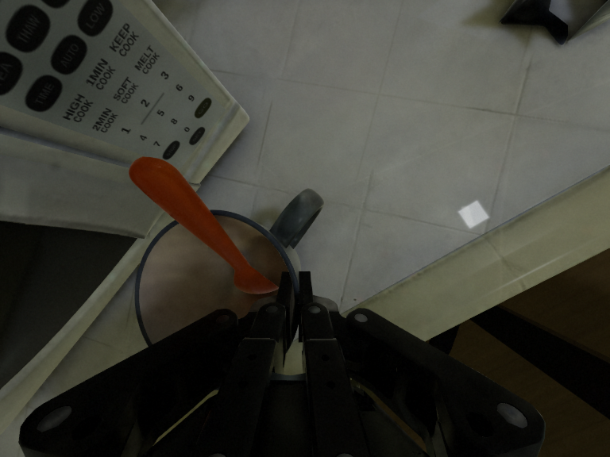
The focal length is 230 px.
Any idea how far the orange spoon at column 174, row 196 is from the surface at column 337, row 140?
(A) 37.1 cm
(B) 17.1 cm
(C) 175.0 cm
(D) 80.6 cm
B
What is the true 3D distance from the surface at column 297, row 8 to the surface at column 188, row 81?
(A) 30.3 cm
(B) 17.3 cm
B
So how far away from us is the orange spoon at column 174, row 196 in this picture?
(A) 6.0 cm
(B) 10.2 cm
B
Does the camera see the surface at column 188, row 81 at a greater distance than the surface at column 529, row 291?
(A) No
(B) Yes
A
